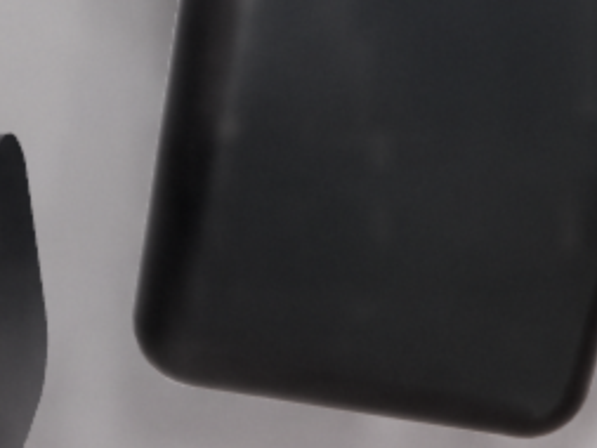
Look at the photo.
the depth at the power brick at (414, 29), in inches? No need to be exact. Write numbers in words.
Four inches
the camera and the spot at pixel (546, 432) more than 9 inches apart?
No
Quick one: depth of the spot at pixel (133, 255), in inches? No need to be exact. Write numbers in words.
Eight inches
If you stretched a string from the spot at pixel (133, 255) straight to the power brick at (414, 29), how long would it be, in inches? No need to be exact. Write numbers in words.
Four inches
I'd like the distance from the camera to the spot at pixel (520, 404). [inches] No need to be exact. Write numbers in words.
Four inches
